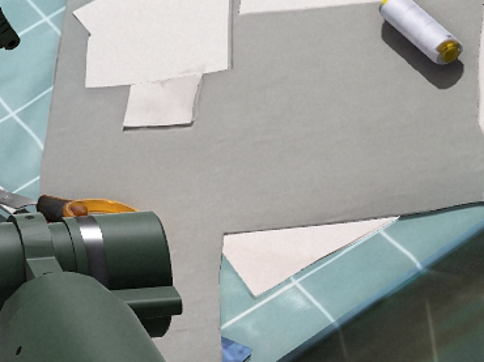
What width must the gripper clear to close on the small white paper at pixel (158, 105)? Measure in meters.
0.04
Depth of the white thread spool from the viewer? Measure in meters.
1.74
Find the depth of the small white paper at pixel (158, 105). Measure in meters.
1.77
